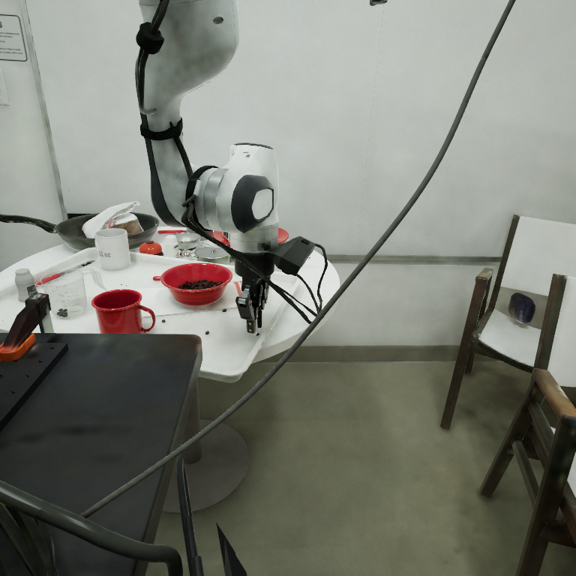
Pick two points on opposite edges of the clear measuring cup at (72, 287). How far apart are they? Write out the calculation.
Real span ≈ 10.2 cm
Opposite edges: (61, 269), (86, 309)
Span in pixels = √((86 - 61)² + (309 - 269)²) = 47 px
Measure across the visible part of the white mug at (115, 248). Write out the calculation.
Real span ≈ 7.9 cm
Opposite edges: (97, 251), (128, 247)
Span in pixels = √((128 - 97)² + (251 - 247)²) = 31 px
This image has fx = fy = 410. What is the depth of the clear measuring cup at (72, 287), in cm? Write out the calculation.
Depth = focal length · real span / span in pixels = 410 · 10.2 / 47 = 89.0 cm
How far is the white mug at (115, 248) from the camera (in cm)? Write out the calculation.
Depth = focal length · real span / span in pixels = 410 · 7.9 / 31 = 104.5 cm
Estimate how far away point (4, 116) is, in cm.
146.2
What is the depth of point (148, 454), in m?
0.332
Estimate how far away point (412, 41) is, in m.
1.437
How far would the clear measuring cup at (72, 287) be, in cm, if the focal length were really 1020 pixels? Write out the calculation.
Depth = focal length · real span / span in pixels = 1020 · 10.2 / 47 = 221.4 cm
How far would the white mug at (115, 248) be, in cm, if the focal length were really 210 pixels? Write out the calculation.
Depth = focal length · real span / span in pixels = 210 · 7.9 / 31 = 53.5 cm
